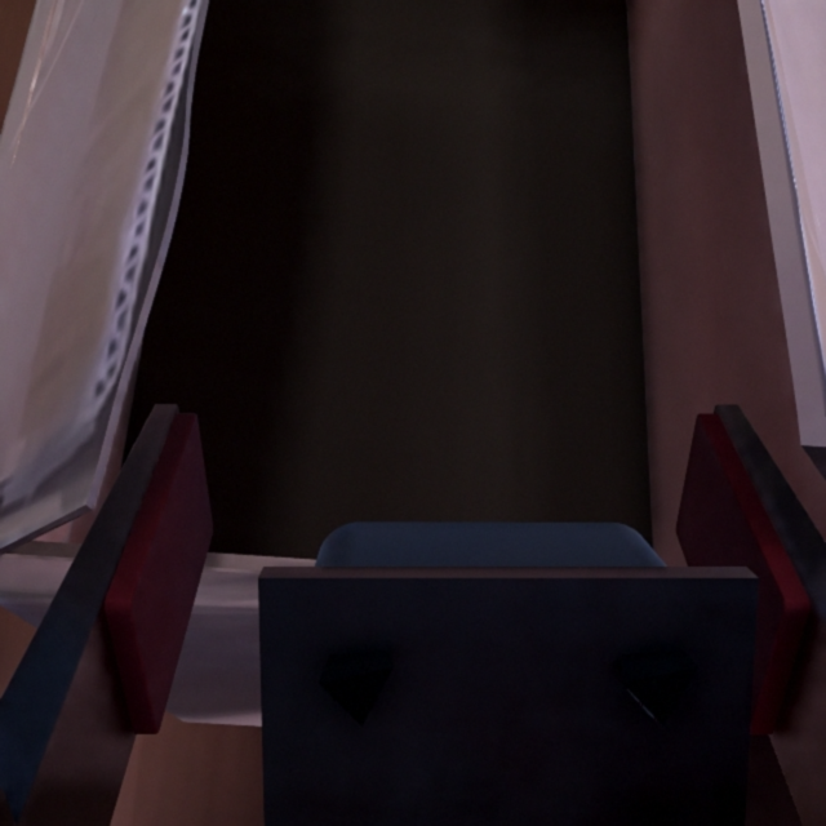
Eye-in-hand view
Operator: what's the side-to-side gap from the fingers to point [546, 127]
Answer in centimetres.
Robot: 4.3 centimetres right.
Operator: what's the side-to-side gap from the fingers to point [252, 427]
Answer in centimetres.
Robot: 5.4 centimetres left.
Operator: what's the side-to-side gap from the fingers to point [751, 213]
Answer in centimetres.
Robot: 7.9 centimetres right.
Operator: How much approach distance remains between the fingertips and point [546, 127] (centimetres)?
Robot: 22.8 centimetres.
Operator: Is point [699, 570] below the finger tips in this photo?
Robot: Yes.
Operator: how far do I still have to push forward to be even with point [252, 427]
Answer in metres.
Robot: 0.125 metres.
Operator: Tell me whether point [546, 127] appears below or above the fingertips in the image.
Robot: Above.
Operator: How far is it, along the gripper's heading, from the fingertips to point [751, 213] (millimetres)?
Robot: 106 millimetres.
